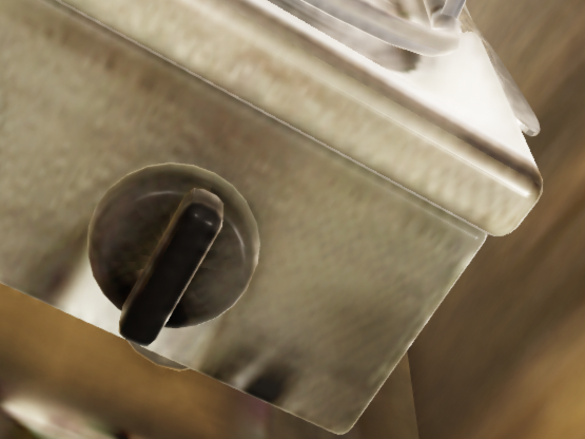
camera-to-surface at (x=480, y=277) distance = 35.4 cm
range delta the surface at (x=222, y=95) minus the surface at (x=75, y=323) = -7.5 cm
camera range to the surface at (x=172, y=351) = 24.6 cm
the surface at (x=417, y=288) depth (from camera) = 24.0 cm
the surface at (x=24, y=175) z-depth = 22.6 cm
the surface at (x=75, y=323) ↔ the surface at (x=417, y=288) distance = 10.9 cm
